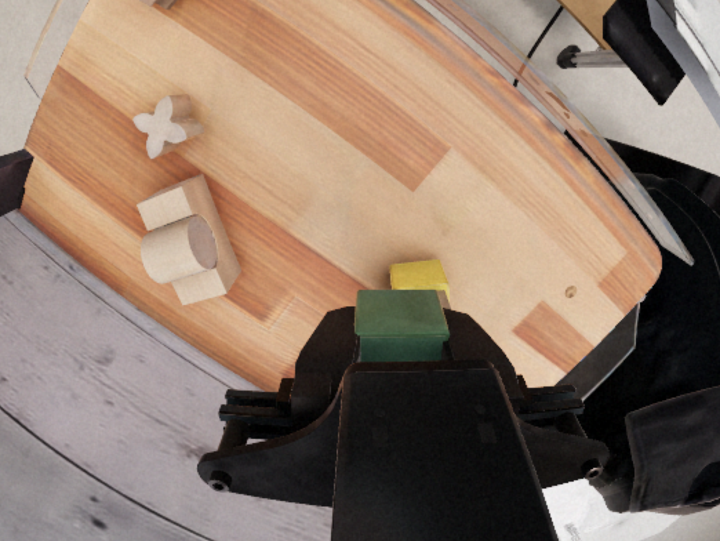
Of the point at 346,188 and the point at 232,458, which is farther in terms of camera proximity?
the point at 346,188

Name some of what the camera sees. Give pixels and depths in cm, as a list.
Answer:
- wooden plus (174, 115): 18.0 cm
- wooden cylinder (167, 244): 18.6 cm
- wooden block (199, 202): 20.2 cm

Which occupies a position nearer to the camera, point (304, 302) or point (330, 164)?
point (330, 164)

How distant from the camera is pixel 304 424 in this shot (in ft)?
0.32

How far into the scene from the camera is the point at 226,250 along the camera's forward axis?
0.729 ft

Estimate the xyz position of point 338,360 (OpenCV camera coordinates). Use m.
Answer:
(-0.006, 0.024, 0.107)

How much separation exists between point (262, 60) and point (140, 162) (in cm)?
9.1

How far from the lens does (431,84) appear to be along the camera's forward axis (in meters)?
0.19

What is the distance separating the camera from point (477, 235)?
22.6 centimetres

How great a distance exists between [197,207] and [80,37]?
0.13 meters

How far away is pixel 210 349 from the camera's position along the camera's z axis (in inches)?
10.35

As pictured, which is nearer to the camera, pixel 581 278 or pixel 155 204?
pixel 155 204

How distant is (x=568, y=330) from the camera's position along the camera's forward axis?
253mm

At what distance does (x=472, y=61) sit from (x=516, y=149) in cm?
5.3

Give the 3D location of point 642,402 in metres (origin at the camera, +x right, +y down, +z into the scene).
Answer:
(0.239, 0.114, 0.286)

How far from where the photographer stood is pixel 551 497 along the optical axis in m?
0.41

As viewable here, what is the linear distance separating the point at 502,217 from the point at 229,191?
0.497 feet

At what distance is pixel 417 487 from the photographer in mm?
49
